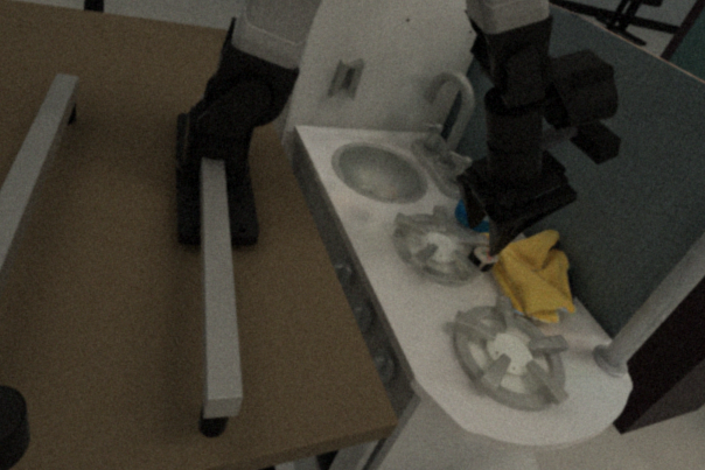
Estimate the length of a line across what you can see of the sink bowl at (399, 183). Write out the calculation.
Physical size ≈ 15.9 cm
Opposite edges: (331, 157), (427, 189)
Size in the image = √((427 - 331)² + (189 - 157)²) = 101 px
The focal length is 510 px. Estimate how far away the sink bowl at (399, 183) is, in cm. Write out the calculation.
Distance = focal length · physical size / size in the image = 510 · 15.9 / 101 = 80.3 cm
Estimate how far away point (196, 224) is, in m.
0.440
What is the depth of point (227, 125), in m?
0.437
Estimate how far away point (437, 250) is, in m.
0.659
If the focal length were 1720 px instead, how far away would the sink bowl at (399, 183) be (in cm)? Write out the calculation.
Distance = focal length · physical size / size in the image = 1720 · 15.9 / 101 = 270.8 cm
